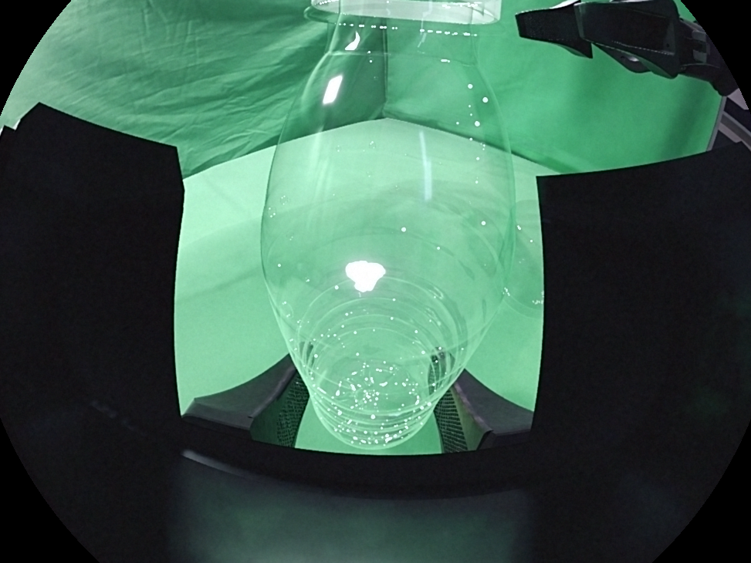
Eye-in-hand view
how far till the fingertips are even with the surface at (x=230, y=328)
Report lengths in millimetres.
Ignoring sideways offset, the surface at (x=230, y=328) is ahead of the fingertips along the gripper's axis by 66mm.
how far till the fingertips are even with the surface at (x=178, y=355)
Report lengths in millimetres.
Ignoring sideways offset, the surface at (x=178, y=355) is ahead of the fingertips along the gripper's axis by 35mm.
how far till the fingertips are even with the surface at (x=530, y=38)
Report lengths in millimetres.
Ignoring sideways offset, the surface at (x=530, y=38) is ahead of the fingertips along the gripper's axis by 76mm.
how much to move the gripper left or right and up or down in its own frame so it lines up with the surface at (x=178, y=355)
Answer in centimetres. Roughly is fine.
To center the surface at (x=178, y=355) on the tool axis, the gripper moves 16cm left and 4cm down.
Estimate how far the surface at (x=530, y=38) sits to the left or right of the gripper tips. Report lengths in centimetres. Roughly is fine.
To be in line with the surface at (x=530, y=38), the fingertips should slide 12cm right.
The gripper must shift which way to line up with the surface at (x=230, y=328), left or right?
In the photo, the surface at (x=230, y=328) is found to the left of the gripper.
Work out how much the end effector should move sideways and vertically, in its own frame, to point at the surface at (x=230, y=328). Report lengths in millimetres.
To line the gripper up with the surface at (x=230, y=328) in its own frame, it should move 118mm left and 23mm down.
